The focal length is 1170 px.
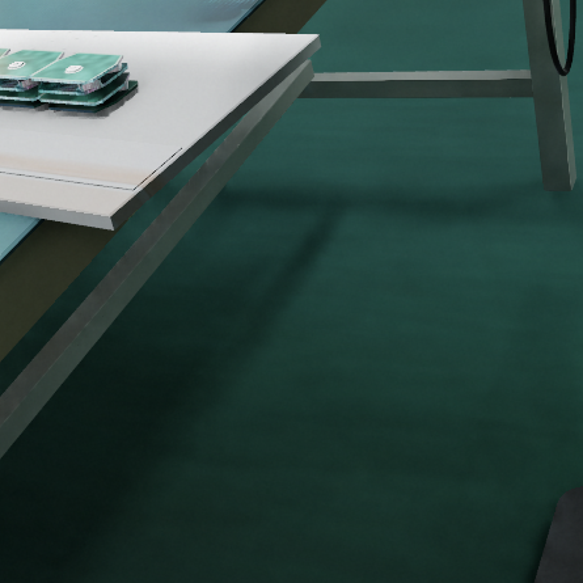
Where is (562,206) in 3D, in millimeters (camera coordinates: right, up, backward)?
(384, 123, -1684)

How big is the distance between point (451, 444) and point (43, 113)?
0.983m

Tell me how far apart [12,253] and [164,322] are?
1281 millimetres

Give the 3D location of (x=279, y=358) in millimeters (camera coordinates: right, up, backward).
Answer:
(-16, -84, -1518)

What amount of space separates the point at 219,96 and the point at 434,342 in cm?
111.5

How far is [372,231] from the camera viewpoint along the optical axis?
1727 millimetres

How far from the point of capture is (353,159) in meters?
1.921

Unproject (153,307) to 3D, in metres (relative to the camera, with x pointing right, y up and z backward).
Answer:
(-0.197, -0.022, -1.671)

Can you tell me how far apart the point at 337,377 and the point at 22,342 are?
1.580 feet

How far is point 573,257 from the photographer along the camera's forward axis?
1.578 metres

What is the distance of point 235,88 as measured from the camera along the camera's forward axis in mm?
399

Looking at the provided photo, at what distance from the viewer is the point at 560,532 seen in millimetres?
1163

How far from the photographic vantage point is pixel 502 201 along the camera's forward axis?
1727 mm

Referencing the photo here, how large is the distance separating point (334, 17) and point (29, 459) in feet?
4.423

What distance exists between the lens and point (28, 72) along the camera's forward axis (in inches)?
16.13

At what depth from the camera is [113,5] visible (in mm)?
517

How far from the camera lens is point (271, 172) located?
1.938 metres
